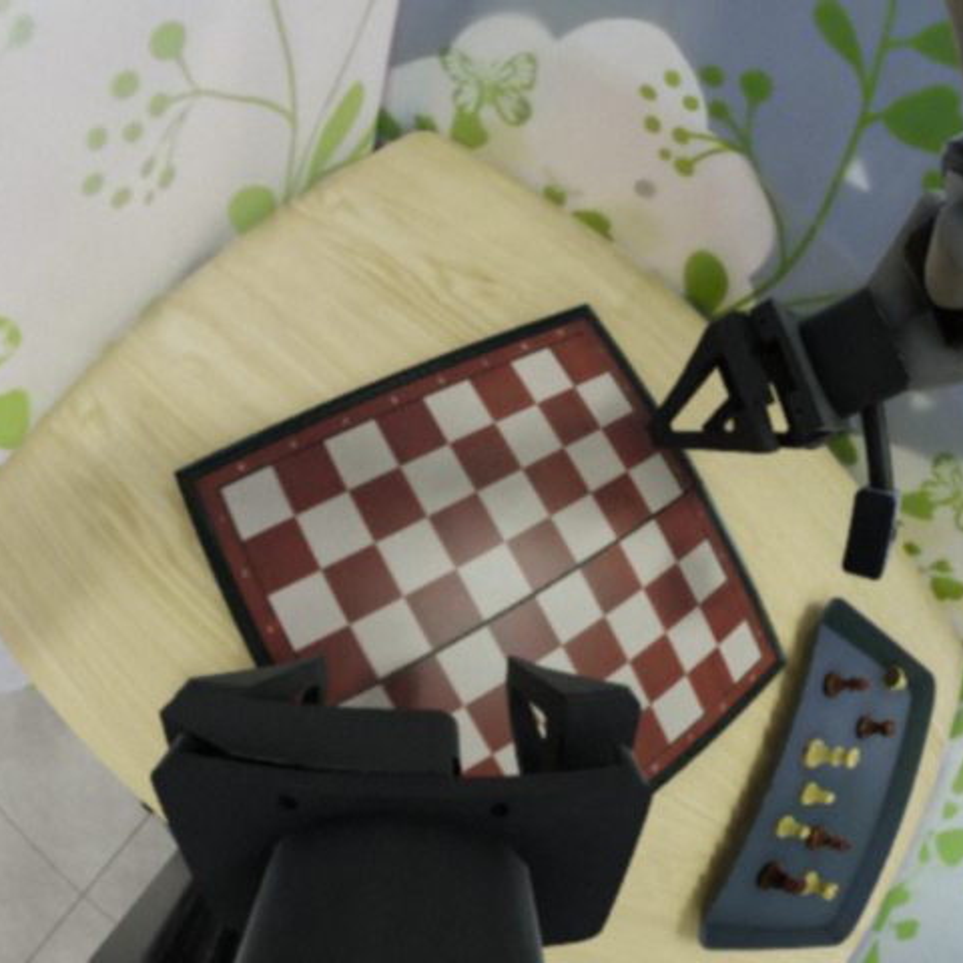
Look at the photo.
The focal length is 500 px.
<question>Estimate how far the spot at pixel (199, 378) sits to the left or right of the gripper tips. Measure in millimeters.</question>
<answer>left: 161 mm</answer>
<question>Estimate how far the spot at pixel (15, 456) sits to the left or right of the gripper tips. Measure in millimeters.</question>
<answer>left: 307 mm</answer>
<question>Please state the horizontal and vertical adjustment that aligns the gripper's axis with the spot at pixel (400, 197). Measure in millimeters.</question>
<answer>left: 27 mm, up: 293 mm</answer>
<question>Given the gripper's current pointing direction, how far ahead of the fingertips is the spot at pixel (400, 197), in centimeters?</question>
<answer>26.7 cm</answer>
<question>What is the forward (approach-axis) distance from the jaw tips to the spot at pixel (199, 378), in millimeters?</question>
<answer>159 mm</answer>
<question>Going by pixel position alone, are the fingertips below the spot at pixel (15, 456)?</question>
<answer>yes</answer>
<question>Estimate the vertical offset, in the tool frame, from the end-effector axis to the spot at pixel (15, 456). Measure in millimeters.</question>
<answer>up: 76 mm</answer>
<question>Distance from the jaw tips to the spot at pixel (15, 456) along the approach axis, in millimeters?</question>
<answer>107 mm</answer>
